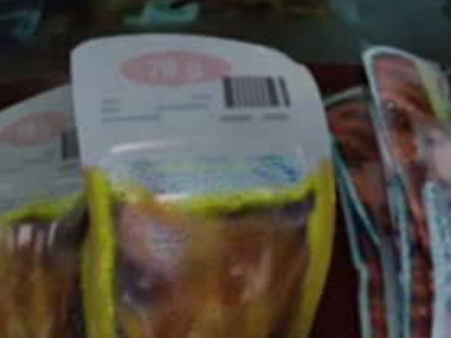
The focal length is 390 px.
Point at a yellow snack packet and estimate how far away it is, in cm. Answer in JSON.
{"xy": [252, 233], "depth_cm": 10.3}
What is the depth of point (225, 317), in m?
0.100
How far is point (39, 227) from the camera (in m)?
0.141
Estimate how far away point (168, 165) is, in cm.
10.9
